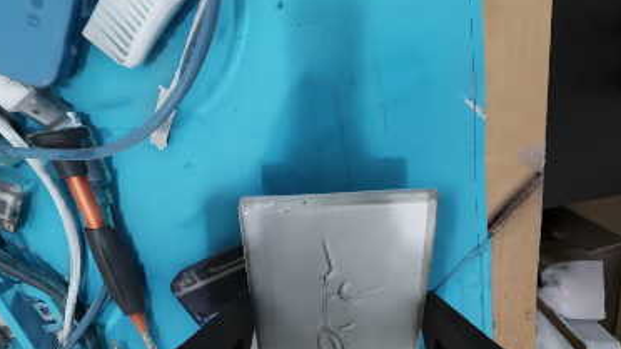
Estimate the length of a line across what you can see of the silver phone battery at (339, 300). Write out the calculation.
Physical size ≈ 5.9 cm
Edge pixels: (252, 305), (425, 296)
Size in the image = √((425 - 252)² + (305 - 296)²) = 173 px
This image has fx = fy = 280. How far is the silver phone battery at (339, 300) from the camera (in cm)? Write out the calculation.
Depth = focal length · physical size / size in the image = 280 · 5.9 / 173 = 9.5 cm
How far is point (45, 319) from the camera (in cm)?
14.4
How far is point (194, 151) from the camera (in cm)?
12.1
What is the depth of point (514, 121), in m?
0.12
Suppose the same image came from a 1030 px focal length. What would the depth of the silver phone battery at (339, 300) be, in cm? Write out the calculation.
Depth = focal length · physical size / size in the image = 1030 · 5.9 / 173 = 35.1 cm
